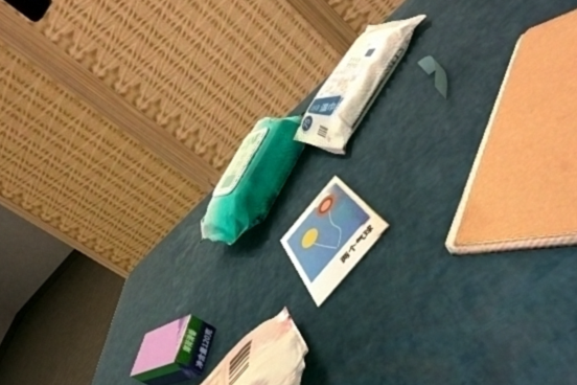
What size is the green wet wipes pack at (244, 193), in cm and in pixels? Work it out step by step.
Actual span ≈ 17.5 cm
Endpoints: (219, 240), (287, 117)
Apparent span = sqrt((287 - 219)^2 + (240 - 117)^2) = 141 px
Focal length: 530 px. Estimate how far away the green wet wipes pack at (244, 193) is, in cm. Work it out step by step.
Depth = focal length * actual span / apparent span = 530 * 17.5 / 141 = 65.8 cm
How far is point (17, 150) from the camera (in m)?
1.273
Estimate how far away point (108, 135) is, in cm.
121.7
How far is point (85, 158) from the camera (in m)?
1.272
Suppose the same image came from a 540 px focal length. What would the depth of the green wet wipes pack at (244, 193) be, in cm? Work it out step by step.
Depth = focal length * actual span / apparent span = 540 * 17.5 / 141 = 67.0 cm
